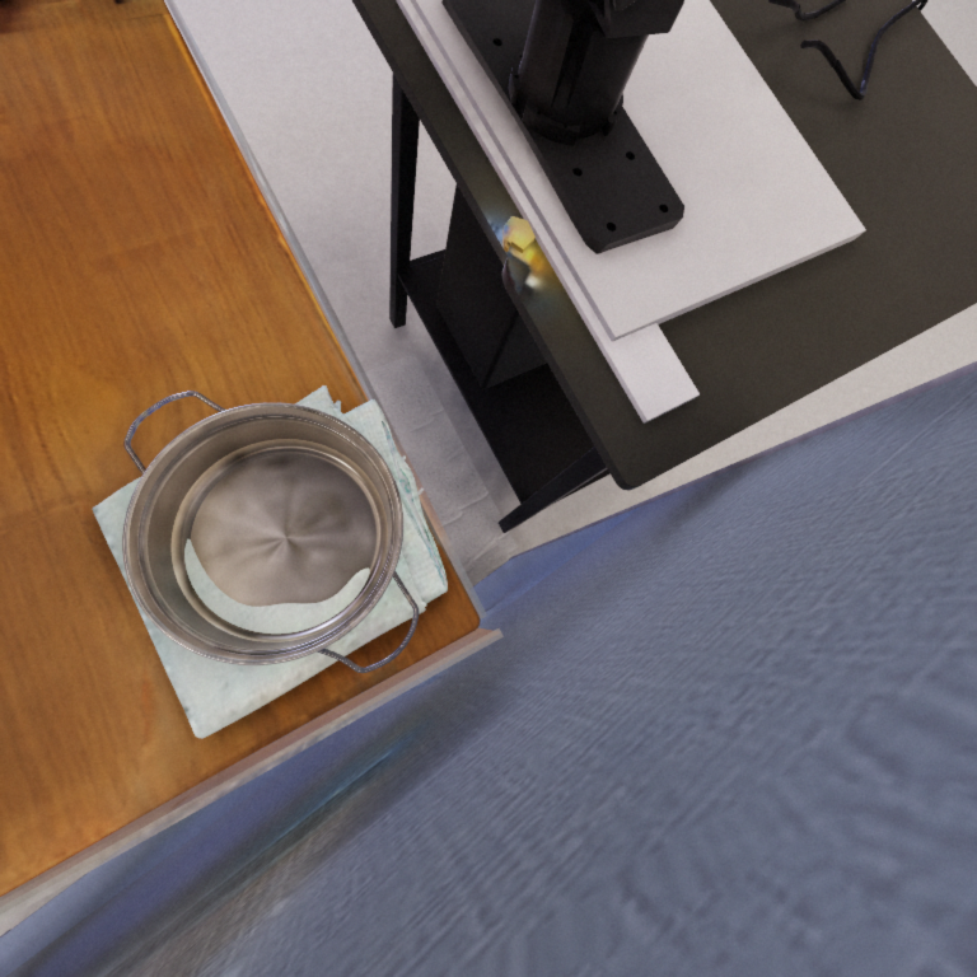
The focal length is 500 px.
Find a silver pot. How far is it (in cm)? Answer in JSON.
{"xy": [225, 480], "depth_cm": 21.7}
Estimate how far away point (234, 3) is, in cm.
111.2
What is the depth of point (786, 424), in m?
1.14
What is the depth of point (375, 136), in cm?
110.3
